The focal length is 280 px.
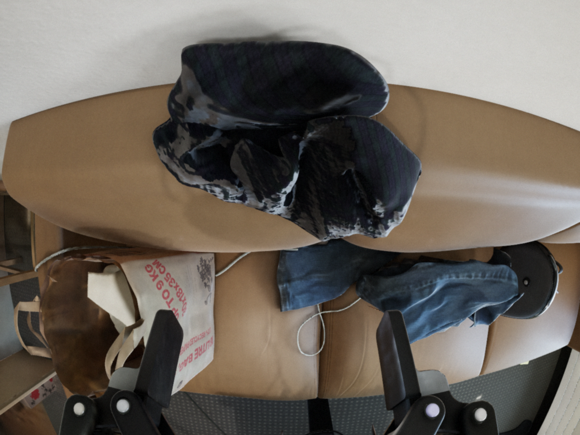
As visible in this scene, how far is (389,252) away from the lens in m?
0.701

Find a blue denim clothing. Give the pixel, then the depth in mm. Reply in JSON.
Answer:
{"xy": [487, 295], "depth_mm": 471}

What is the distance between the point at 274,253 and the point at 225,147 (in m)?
0.490

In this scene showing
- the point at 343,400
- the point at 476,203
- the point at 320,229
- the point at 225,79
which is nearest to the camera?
the point at 225,79

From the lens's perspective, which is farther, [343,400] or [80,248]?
[343,400]

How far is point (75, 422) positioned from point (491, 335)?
1.054 meters

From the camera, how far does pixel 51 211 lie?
36.0cm

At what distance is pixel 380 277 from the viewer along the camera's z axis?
0.592 m

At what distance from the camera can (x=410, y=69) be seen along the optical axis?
0.840ft

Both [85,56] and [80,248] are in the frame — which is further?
[80,248]

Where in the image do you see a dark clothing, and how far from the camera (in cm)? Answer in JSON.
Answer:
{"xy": [229, 123], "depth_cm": 22.6}

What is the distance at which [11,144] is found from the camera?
296mm

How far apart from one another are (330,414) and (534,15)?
1.119m

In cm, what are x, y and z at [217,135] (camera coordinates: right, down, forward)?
(-6.5, -7.3, 24.0)

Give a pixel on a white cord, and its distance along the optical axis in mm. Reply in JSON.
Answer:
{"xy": [45, 260], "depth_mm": 449}

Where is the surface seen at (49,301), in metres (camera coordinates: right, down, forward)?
(-0.449, 0.156, 0.373)

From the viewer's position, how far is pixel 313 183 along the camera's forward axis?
0.824 ft

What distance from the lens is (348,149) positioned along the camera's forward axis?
0.666 ft

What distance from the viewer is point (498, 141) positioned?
296mm

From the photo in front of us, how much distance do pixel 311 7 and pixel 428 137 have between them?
0.204m
